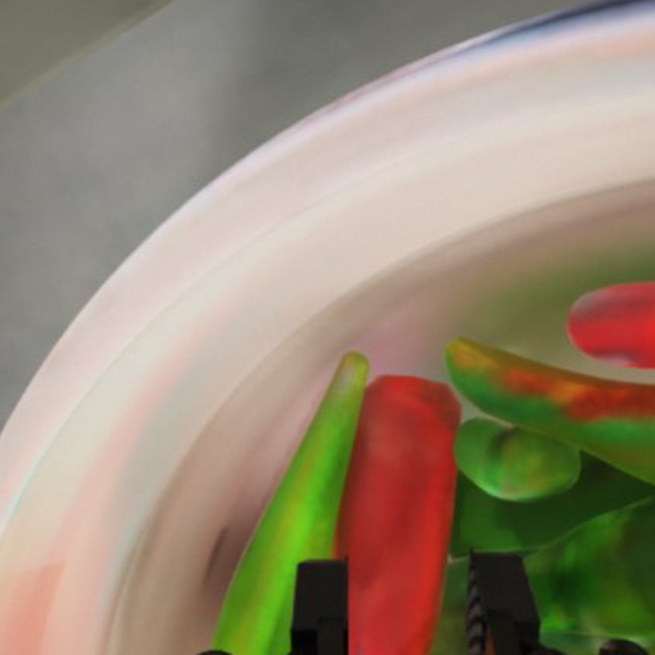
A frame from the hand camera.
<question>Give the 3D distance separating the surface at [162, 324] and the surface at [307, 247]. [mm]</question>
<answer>Approx. 24 mm.</answer>
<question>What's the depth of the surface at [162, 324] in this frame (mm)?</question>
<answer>Approx. 144 mm.</answer>
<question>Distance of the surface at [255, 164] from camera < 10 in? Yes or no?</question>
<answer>Yes.</answer>
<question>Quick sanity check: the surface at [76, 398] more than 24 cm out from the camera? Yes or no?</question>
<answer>No.</answer>
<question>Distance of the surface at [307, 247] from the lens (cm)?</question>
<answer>Approx. 14.1 cm.</answer>
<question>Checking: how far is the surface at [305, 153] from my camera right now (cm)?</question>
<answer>Approx. 12.7 cm.</answer>
